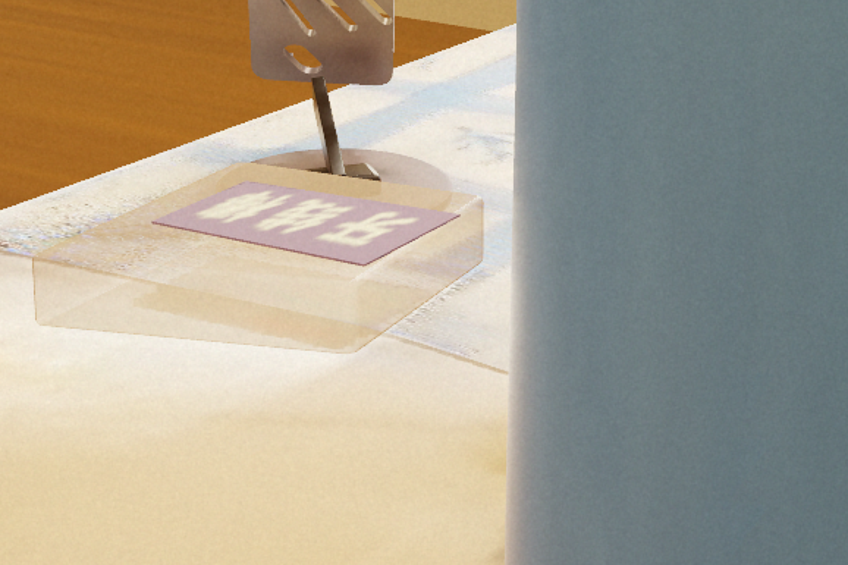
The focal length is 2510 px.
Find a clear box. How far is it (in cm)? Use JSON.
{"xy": [231, 235], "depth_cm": 80.0}
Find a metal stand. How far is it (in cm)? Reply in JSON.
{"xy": [373, 65], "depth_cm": 93.3}
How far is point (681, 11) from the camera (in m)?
0.490
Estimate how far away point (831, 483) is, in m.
0.512
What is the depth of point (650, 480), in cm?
52.3
